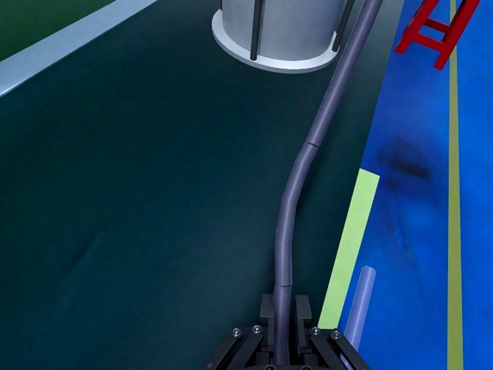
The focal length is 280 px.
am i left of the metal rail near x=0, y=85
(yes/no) No.
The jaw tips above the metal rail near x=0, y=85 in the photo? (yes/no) No.
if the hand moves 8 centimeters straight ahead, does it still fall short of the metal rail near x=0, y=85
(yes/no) Yes.
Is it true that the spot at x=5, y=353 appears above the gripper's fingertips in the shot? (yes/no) No.
